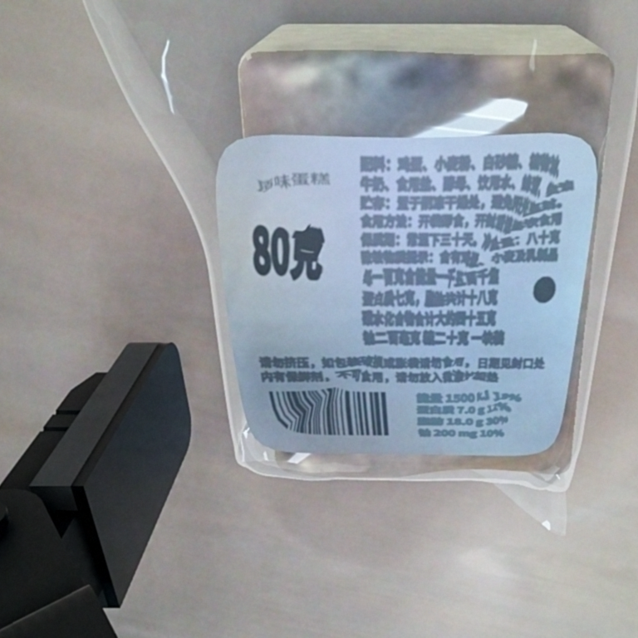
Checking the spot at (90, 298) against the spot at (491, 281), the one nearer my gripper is the spot at (491, 281).
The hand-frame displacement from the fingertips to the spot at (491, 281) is 1.2 cm to the right, 1.5 cm up and 0.6 cm forward.
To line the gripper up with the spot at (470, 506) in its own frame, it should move 1.8 cm to the right and 9.0 cm down.
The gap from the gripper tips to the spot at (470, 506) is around 10.8 cm.
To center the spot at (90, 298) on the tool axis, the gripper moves 8.7 cm to the left and 1.5 cm down.
